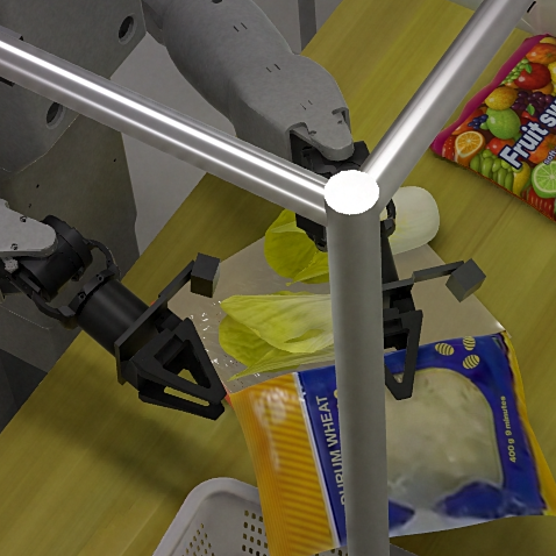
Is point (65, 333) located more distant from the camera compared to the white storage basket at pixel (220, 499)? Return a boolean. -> True
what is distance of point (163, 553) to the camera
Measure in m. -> About 1.84 m
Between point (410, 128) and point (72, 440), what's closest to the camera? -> Point (410, 128)
